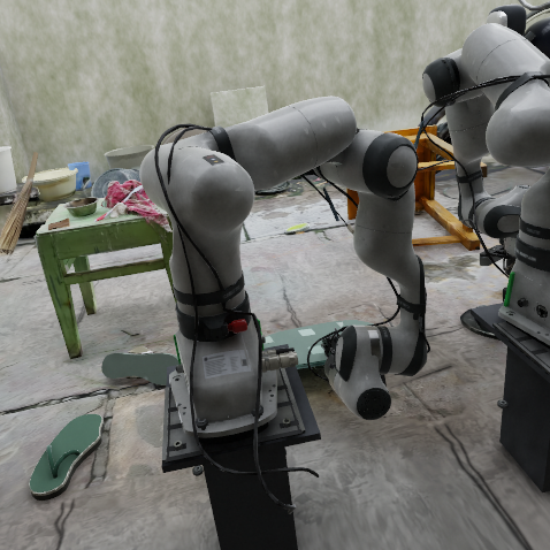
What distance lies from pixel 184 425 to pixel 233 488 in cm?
16.7

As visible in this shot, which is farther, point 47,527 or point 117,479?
point 117,479

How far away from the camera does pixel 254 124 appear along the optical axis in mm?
700

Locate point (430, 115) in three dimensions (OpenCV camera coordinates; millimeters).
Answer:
(845, -867, 2552)

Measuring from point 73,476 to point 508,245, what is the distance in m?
1.21

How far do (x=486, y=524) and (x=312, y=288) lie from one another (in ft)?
3.34

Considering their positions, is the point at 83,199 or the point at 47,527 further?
the point at 83,199

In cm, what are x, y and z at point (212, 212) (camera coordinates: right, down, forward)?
(-7.9, -7.9, 59.3)

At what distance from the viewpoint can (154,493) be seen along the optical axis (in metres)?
1.05

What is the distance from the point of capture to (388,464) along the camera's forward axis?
1059mm

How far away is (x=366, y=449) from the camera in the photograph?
1101mm

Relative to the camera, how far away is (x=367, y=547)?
0.90 m

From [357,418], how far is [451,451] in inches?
8.66

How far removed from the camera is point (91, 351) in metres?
1.58

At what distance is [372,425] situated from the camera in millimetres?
1164

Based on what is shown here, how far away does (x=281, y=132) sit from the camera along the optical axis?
27.49 inches

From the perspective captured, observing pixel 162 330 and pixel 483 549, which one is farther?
pixel 162 330
